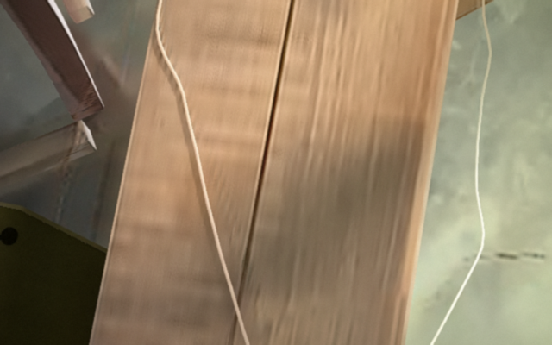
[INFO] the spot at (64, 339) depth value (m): 1.21
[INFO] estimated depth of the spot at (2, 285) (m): 1.22
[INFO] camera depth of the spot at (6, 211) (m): 1.24
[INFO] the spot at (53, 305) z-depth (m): 1.21
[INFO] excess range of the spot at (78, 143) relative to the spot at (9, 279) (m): 0.33
